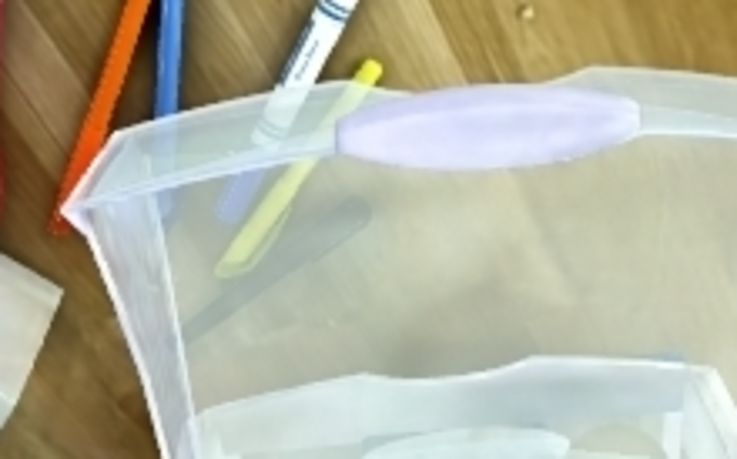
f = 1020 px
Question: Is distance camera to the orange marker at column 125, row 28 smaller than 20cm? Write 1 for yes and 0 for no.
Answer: 0

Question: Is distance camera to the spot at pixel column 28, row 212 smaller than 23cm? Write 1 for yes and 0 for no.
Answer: 0

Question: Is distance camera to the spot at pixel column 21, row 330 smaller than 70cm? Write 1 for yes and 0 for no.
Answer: 1

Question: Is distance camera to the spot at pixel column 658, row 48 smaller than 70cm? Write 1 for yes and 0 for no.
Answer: 1

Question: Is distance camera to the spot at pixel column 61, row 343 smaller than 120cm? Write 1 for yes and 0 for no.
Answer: 1

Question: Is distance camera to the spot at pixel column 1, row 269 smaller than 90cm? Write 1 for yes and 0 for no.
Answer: 1

